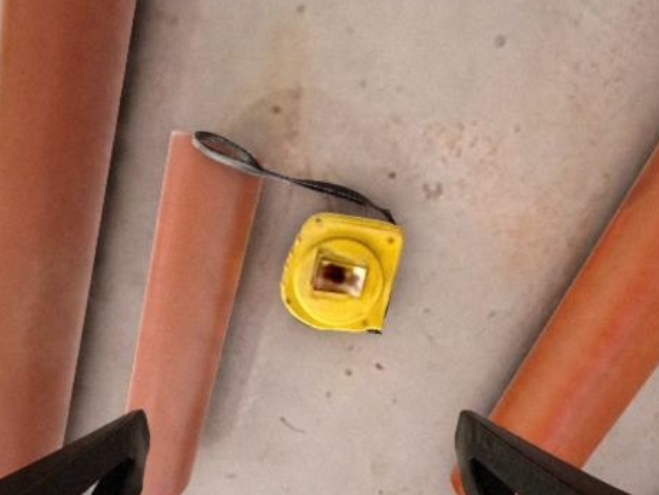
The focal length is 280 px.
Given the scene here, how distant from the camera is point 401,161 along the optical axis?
0.718 ft

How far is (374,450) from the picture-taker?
0.798 ft

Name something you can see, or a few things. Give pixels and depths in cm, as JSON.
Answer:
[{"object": "short orange pipe offcut", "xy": [173, 325], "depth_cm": 15.9}, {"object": "long orange pipe", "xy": [50, 153], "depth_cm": 14.9}, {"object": "yellow tape measure", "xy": [331, 256], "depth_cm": 18.0}]

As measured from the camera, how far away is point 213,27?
0.199 m

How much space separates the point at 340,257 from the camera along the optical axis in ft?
0.591

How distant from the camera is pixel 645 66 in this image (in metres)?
0.227

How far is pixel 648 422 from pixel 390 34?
382 mm

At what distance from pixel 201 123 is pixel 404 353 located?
23.5cm

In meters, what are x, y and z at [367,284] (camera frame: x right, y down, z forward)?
(0.022, 0.026, 0.184)

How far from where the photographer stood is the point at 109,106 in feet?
0.558

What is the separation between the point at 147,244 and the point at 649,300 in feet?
1.087

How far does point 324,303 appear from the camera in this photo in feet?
0.599

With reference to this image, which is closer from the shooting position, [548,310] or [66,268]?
[66,268]

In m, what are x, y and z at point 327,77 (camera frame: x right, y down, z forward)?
(-0.005, -0.112, 0.209)

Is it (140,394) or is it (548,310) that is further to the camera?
(548,310)

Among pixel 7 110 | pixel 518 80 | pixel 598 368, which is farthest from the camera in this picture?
pixel 518 80

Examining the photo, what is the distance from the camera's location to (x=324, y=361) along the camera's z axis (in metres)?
0.230

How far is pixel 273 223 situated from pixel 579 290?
0.219 meters
